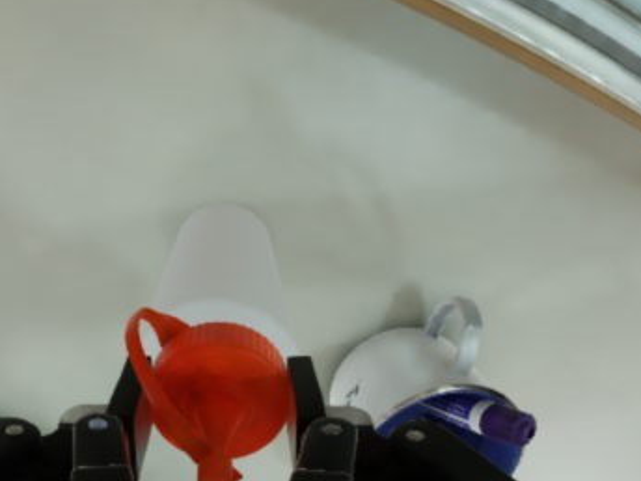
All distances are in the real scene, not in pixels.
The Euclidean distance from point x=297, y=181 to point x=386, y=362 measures 111 mm.
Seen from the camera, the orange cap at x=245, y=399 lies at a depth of 162 mm.
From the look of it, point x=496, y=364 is 378 mm from the camera.
